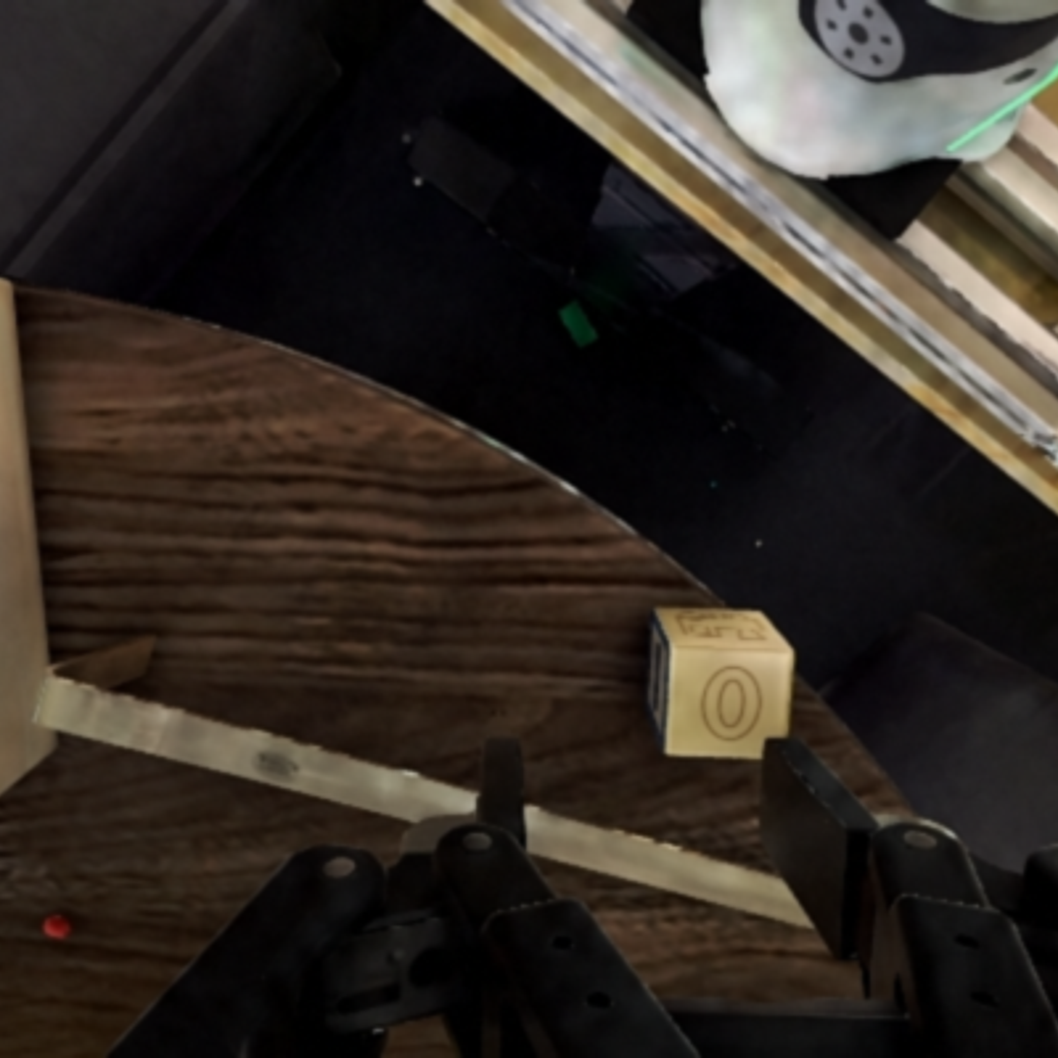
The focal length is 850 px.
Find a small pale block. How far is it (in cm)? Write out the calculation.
Pixel: (731, 681)
Edge pixels: (645, 680), (793, 686)
Apparent size = sqrt((793 - 645)**2 + (686 - 680)**2) = 148 px
True size ~ 4.0 cm
Depth = focal length * true size / apparent size = 850 * 4.0 / 148 = 23.0 cm
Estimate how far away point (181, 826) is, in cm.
25.1
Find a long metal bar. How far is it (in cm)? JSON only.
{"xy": [70, 683], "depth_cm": 19.8}
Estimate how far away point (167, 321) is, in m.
0.23
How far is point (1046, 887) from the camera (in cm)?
11.1
